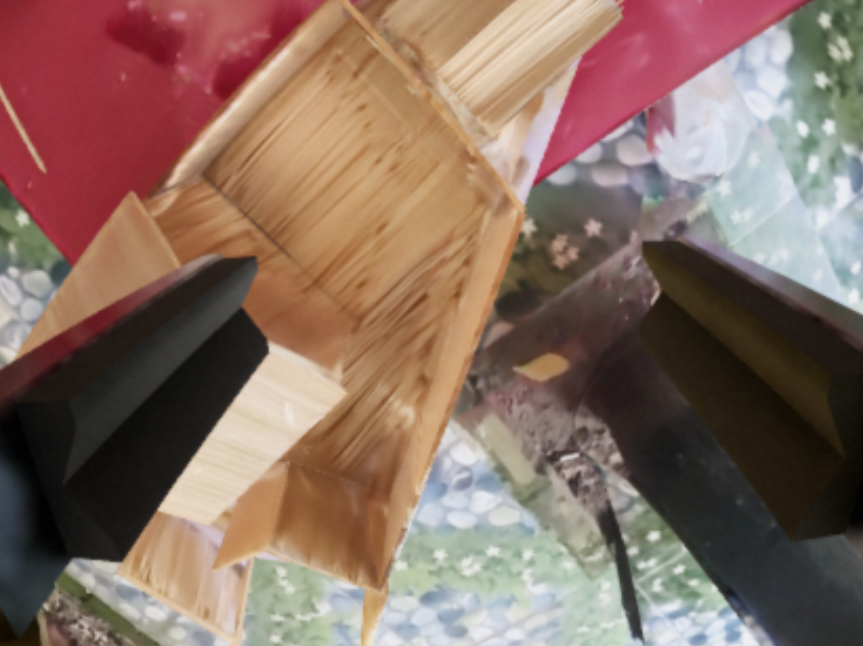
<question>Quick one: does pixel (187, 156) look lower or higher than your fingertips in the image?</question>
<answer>Higher.</answer>
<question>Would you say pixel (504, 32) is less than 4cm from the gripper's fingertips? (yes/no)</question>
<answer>No.</answer>
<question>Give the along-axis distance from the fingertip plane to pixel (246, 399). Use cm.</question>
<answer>Around 4.2cm.</answer>
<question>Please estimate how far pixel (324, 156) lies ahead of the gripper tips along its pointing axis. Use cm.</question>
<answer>Around 11.9cm.</answer>
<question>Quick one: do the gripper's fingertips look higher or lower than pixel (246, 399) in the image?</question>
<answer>Higher.</answer>
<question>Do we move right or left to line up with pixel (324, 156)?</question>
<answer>Left.</answer>
